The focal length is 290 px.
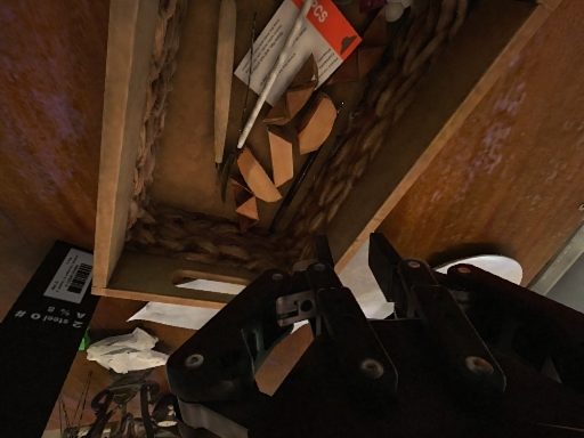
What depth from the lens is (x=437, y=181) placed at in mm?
359

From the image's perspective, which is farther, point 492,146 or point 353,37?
point 492,146

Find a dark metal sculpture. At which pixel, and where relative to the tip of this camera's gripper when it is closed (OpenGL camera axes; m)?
(123,386), offset (-0.330, -0.278, -0.344)

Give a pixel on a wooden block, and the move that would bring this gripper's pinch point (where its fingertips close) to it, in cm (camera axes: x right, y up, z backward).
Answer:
(283, 172), offset (-4.1, 6.4, -11.9)

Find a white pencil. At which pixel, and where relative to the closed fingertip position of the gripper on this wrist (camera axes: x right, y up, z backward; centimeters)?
(283, 54), offset (-3.9, 14.7, -5.7)

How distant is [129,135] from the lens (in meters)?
0.172

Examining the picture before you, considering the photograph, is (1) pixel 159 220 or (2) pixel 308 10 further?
(1) pixel 159 220

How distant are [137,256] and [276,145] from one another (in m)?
0.163

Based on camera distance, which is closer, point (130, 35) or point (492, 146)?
point (130, 35)

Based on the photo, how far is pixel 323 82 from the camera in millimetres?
260

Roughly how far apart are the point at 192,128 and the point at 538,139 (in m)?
0.386

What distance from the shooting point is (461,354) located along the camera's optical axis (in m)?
0.073

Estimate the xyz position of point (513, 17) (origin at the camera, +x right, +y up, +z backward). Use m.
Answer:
(0.118, 0.107, -0.155)

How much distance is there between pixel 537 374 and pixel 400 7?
0.828 ft

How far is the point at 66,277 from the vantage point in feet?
1.044

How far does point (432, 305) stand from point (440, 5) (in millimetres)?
222

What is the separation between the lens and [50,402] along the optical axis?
0.245 m

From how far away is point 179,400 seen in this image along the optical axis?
7.9 cm

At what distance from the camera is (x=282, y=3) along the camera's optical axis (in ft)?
0.690

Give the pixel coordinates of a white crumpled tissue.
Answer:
[122, 359]

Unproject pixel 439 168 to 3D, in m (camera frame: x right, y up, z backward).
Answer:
(0.176, 0.060, -0.346)
